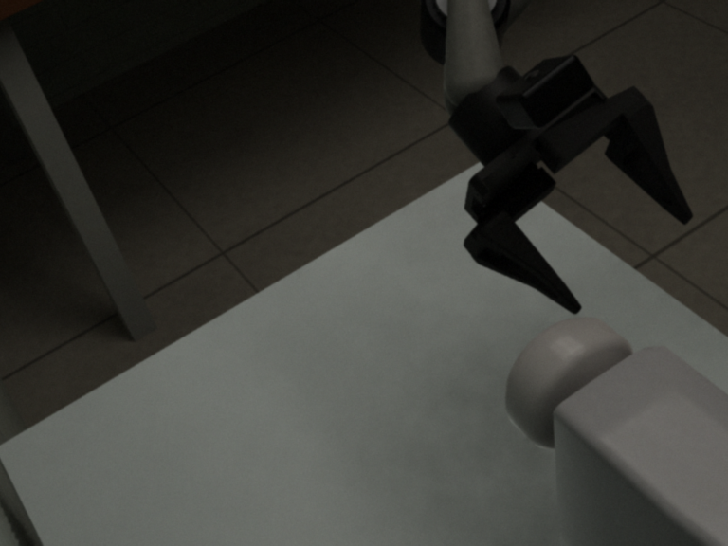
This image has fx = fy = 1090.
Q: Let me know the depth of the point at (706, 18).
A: 2.47 metres.
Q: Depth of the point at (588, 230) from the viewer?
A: 2.06 metres.
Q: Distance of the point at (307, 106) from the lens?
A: 2.53 metres.
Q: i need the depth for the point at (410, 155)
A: 2.32 metres.
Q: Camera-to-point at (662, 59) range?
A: 2.39 metres.
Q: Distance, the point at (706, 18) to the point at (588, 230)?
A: 0.73 metres.
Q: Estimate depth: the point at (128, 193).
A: 2.42 metres.
